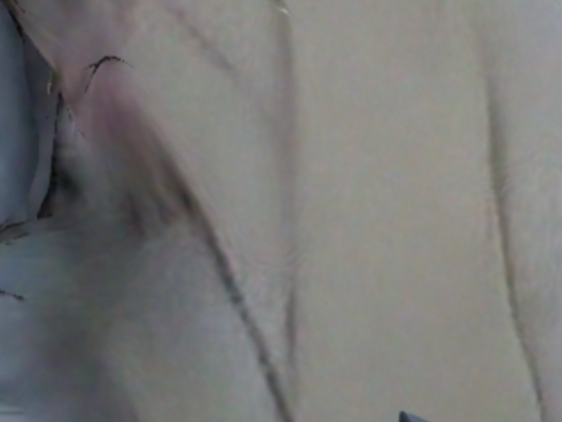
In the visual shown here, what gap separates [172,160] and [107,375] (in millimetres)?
51

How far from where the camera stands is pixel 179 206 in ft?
0.830

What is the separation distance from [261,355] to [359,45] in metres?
0.095

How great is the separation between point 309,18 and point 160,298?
0.089m

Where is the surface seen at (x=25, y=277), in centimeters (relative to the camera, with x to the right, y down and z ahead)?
(-6.1, 1.6, 26.5)

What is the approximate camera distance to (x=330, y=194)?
284mm

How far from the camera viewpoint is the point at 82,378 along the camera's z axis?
9.96 inches

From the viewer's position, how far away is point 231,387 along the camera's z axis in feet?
0.825

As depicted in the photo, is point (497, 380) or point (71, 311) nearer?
point (71, 311)

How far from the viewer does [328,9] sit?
30.2 centimetres

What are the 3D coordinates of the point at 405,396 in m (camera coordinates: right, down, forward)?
(0.031, 0.047, 0.283)

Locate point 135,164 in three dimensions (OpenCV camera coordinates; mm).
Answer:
(-33, -11, 255)

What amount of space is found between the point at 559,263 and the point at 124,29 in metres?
0.150

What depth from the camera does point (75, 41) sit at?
258 millimetres

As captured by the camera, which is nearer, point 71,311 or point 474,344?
point 71,311

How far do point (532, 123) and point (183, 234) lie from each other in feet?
0.428

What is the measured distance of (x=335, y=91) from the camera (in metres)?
0.294

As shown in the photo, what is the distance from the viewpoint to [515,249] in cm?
32.5

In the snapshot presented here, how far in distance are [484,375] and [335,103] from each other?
8.4 cm

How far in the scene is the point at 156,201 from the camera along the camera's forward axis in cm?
25.3
